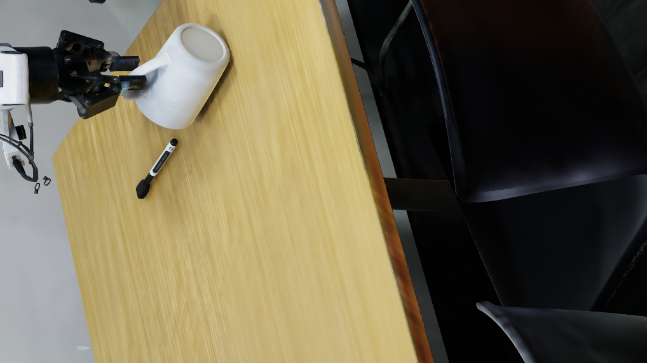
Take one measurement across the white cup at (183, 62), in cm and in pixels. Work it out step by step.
Real size ~ 14.3 cm
Opposite edges: (147, 117), (207, 27)
Size in pixels = sqrt((207 - 147)**2 + (117 - 27)**2) = 108 px
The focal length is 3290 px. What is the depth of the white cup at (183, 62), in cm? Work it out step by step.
Distance = focal length * real size / size in pixels = 3290 * 14.3 / 108 = 435.6 cm
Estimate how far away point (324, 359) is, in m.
4.03
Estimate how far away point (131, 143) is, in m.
4.55
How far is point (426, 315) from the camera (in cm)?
511.3
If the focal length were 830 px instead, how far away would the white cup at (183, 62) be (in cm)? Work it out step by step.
Distance = focal length * real size / size in pixels = 830 * 14.3 / 108 = 109.9 cm
